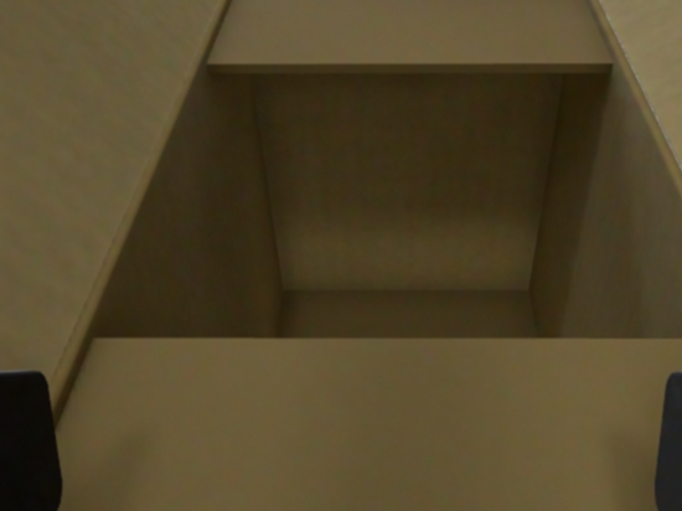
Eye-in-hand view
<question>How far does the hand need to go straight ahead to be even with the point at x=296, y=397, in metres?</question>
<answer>0.029 m.</answer>
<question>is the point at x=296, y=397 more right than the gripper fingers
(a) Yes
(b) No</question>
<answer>b</answer>
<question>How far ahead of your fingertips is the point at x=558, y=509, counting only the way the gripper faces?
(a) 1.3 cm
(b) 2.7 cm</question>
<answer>a</answer>
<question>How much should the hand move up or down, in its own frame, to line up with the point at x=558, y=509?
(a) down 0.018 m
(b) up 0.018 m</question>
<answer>a</answer>
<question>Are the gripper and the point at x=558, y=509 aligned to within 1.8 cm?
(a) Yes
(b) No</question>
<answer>b</answer>
